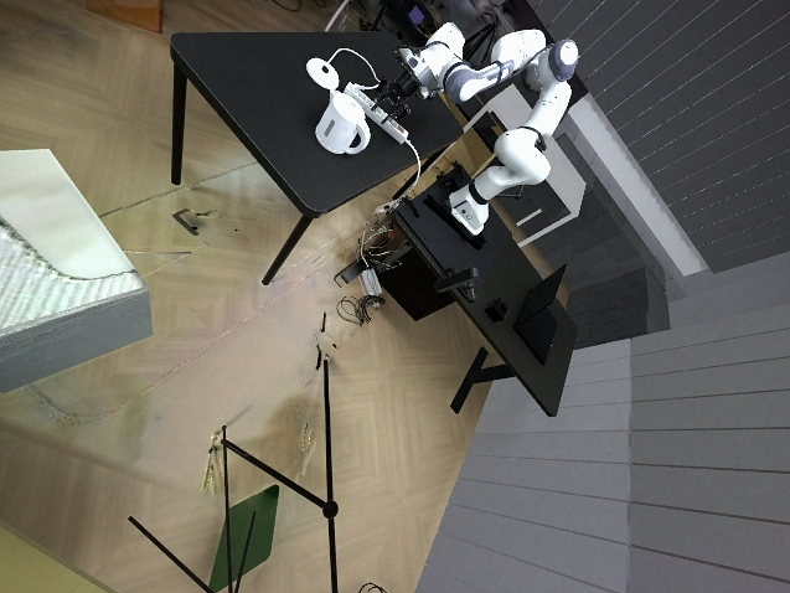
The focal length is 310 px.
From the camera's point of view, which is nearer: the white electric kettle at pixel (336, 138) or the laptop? the white electric kettle
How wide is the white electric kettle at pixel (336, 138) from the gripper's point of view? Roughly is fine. approx. 0.2 m
